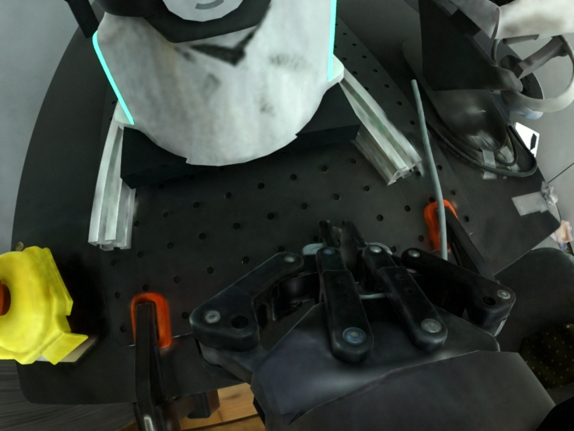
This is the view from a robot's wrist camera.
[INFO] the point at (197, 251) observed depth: 7.4 inches
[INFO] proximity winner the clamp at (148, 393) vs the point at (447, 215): The clamp at (148, 393)
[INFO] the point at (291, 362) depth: 2.8 inches
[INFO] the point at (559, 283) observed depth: 9.9 inches
